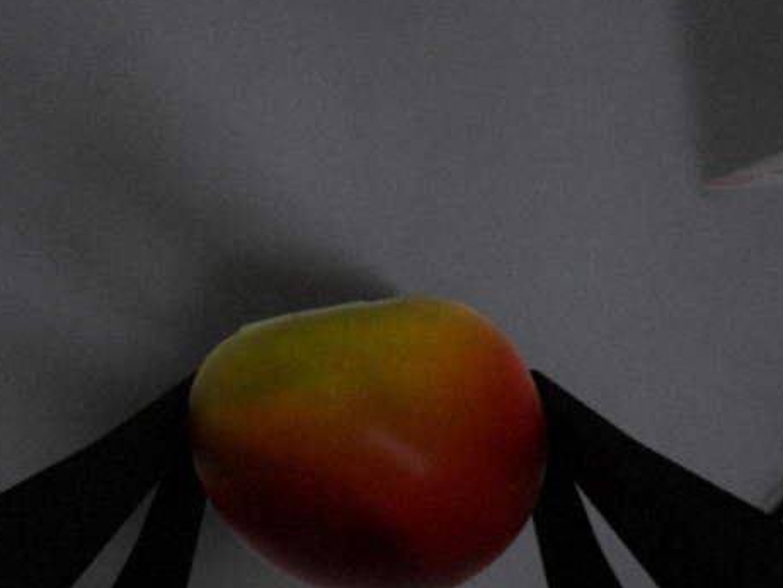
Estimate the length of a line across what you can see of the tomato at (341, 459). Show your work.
Physical size: about 5.7 cm
Edges: (202, 485), (546, 421)
Size in the image = sqrt((546 - 202)^2 + (485 - 421)^2) = 350 px
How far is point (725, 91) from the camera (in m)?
0.18
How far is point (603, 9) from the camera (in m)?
0.16
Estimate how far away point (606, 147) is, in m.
0.17
